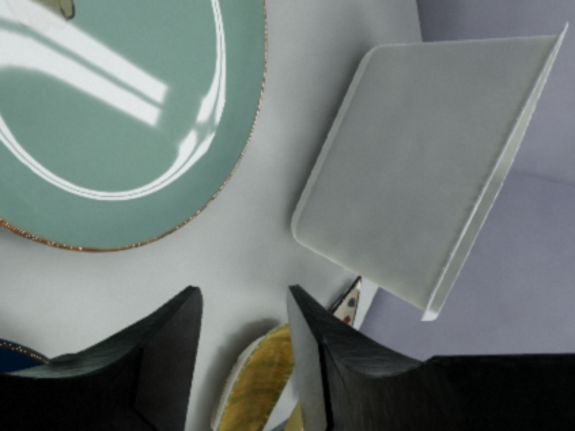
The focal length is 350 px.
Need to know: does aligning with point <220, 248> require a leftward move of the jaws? yes
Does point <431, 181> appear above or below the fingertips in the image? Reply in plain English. Point <431, 181> appears above the fingertips in the image.
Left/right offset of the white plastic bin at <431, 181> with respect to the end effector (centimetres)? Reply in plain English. Probably 16.8 cm right.
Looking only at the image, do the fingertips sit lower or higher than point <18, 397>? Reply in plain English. The fingertips are higher in the image.
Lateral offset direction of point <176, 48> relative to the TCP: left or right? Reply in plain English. left
